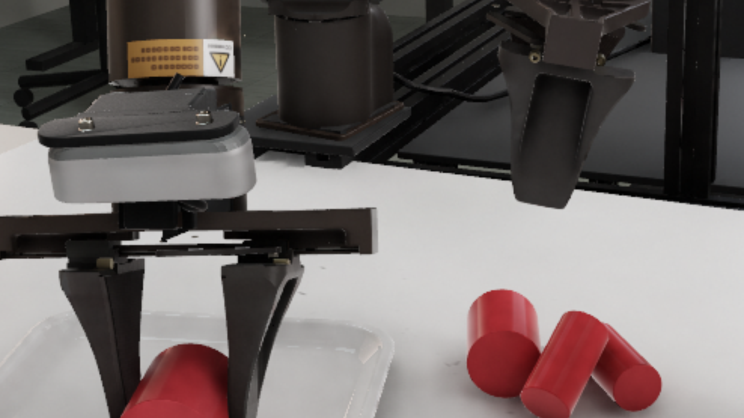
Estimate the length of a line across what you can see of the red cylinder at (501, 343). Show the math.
Real size ≈ 3.4 cm
Edges: (467, 343), (540, 343)
Apparent size = 540 - 467 = 73 px
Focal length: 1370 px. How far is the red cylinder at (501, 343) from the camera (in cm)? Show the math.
Distance = focal length × real size / apparent size = 1370 × 3.4 / 73 = 63.8 cm
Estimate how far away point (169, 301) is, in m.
0.790
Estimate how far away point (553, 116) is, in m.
0.574
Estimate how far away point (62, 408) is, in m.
0.665
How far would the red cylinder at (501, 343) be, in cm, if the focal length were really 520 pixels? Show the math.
Distance = focal length × real size / apparent size = 520 × 3.4 / 73 = 24.2 cm
